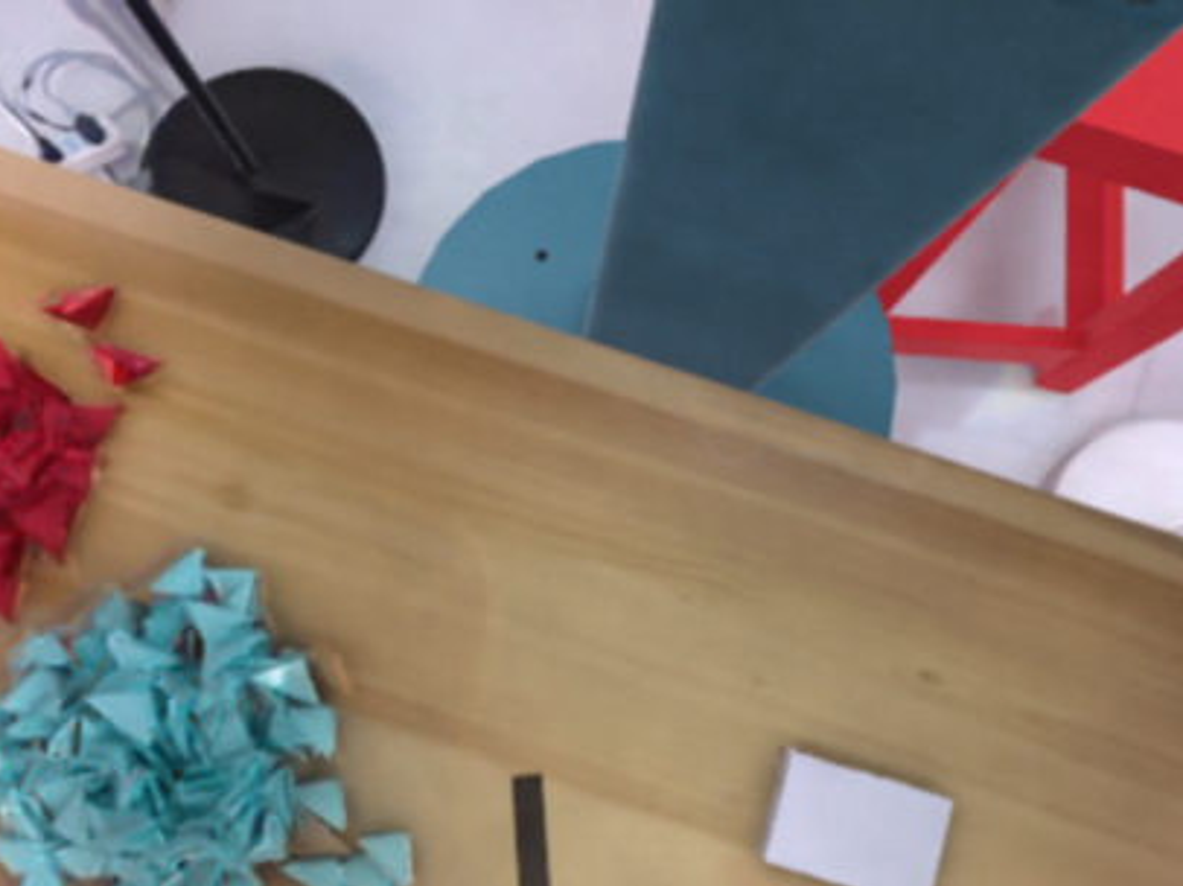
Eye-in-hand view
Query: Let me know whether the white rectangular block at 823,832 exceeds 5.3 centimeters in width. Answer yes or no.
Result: No.
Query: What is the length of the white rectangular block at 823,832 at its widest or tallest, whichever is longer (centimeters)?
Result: 6.3 centimeters.
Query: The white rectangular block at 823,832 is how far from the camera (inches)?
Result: 9.8 inches.
